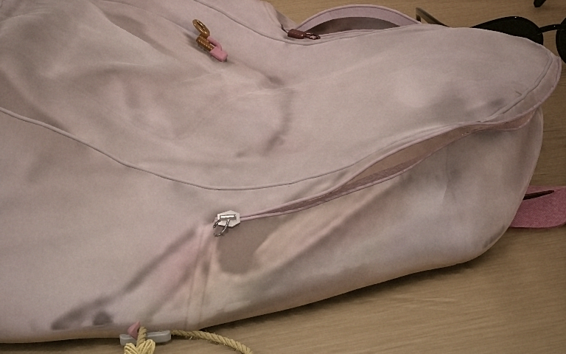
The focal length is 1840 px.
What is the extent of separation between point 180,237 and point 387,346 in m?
0.139

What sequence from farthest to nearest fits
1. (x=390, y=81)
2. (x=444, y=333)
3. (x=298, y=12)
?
1. (x=298, y=12)
2. (x=390, y=81)
3. (x=444, y=333)

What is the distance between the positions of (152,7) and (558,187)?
34.5 cm

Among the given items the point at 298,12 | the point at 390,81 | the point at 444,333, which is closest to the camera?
the point at 444,333

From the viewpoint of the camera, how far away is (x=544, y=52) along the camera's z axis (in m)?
1.223

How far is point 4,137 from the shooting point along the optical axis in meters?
1.097

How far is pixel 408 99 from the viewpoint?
1.164m

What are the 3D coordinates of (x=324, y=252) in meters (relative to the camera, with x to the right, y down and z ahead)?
(0.025, 0.045, 1.088)

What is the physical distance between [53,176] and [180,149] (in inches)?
3.34

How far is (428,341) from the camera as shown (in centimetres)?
107.0

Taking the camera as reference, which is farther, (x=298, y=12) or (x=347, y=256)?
(x=298, y=12)

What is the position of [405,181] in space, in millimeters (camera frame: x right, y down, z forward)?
(73, 2, 1093)

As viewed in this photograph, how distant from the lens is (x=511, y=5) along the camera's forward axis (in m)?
1.535

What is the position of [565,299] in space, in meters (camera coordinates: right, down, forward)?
(0.170, 0.073, 1.103)

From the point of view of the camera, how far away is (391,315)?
1.099 m

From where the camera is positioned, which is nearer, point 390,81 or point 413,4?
point 390,81

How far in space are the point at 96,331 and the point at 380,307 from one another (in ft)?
0.562

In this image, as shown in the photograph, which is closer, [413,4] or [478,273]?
[478,273]

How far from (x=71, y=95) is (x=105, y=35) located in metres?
0.116

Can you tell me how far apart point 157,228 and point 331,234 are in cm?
10.3

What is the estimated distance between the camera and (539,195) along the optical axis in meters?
1.225

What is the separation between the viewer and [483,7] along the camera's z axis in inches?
60.48

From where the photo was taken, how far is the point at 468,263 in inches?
45.25
